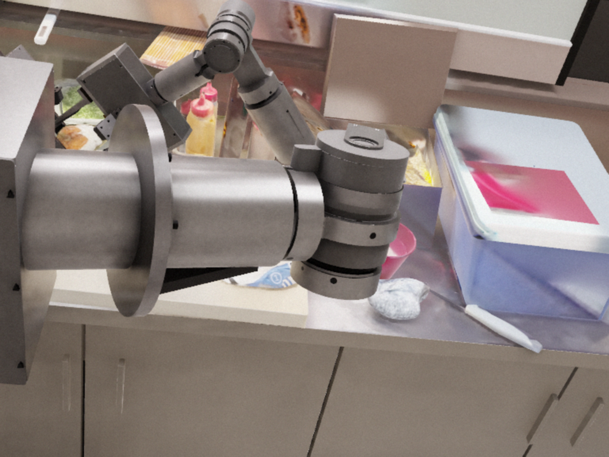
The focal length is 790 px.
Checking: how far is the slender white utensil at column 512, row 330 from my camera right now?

1.48 m

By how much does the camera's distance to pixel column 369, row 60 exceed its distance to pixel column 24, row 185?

0.94 m

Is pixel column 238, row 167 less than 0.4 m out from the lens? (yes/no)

no

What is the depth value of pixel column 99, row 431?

1.62 m

